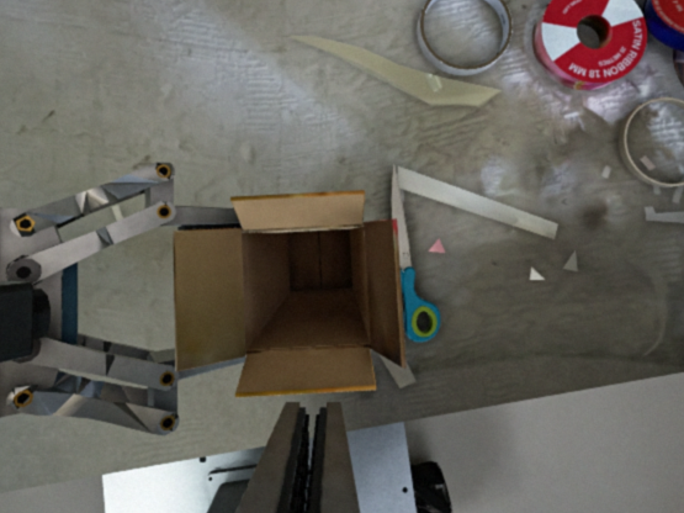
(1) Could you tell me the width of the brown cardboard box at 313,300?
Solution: From the image, the width of the brown cardboard box at 313,300 is estimated at 3.5 inches.
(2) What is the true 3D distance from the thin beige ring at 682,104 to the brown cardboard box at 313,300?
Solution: The thin beige ring at 682,104 and the brown cardboard box at 313,300 sit about 14.4 inches from each other.
